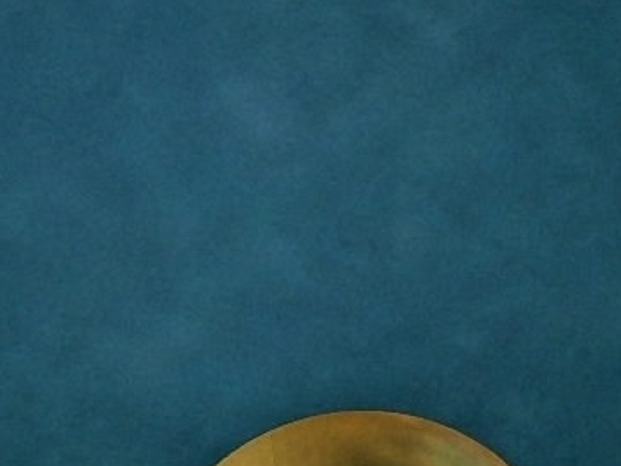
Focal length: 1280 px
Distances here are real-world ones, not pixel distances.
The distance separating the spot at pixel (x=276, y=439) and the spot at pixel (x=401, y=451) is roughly 3.1 cm.
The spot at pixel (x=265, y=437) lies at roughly 29.2 cm from the camera.
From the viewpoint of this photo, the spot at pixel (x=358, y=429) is 28.5 cm away.
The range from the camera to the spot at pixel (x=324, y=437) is 28.3 cm.
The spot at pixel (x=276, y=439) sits 28.9 cm from the camera.
